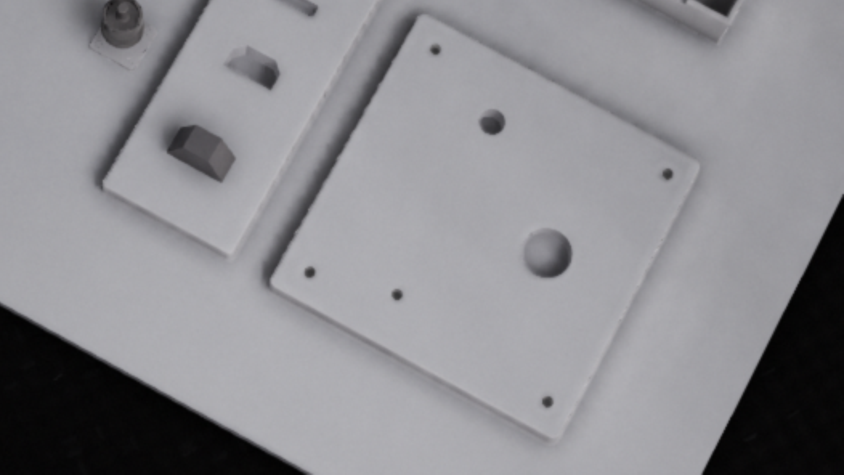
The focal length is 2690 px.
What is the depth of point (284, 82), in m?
0.92
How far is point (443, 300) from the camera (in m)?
0.90
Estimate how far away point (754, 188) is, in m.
0.93
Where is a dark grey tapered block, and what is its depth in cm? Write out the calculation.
Pixel: (188, 142)
Edges: (176, 136), (231, 166)
Apparent size = sqrt((231 - 176)^2 + (166 - 136)^2) = 63 px
Real size ≈ 2.1 cm
Depth = focal length * real size / apparent size = 2690 * 2.1 / 63 = 89.7 cm
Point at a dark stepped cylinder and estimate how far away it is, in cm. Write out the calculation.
Pixel: (114, 24)
Edges: (101, 21), (144, 21)
Apparent size = 144 - 101 = 43 px
Real size ≈ 1.4 cm
Depth = focal length * real size / apparent size = 2690 * 1.4 / 43 = 87.6 cm
